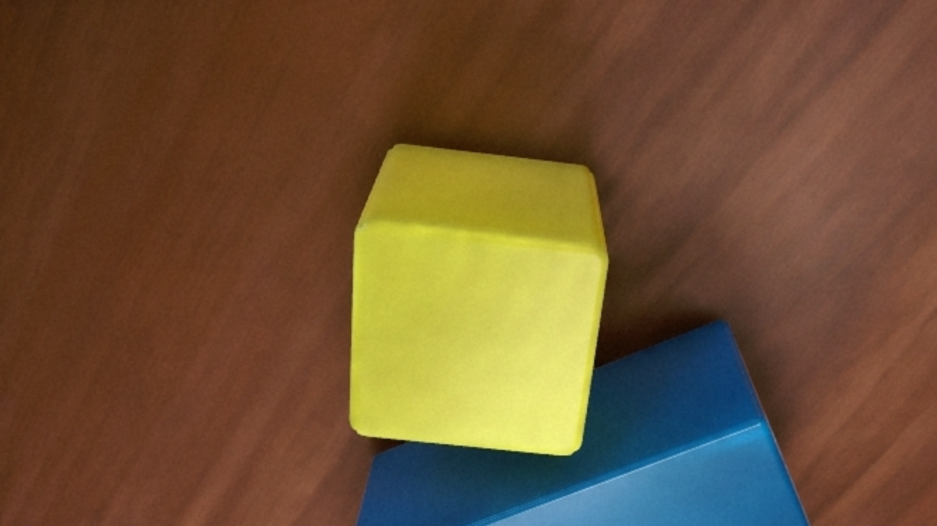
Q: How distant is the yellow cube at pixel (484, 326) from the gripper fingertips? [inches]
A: 0.8 in
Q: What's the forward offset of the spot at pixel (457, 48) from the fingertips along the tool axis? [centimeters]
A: 5.1 cm
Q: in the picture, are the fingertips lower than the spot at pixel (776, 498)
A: no
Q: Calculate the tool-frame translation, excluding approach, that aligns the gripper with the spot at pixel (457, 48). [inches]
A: left 0.1 in and up 0.9 in
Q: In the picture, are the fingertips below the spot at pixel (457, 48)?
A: yes
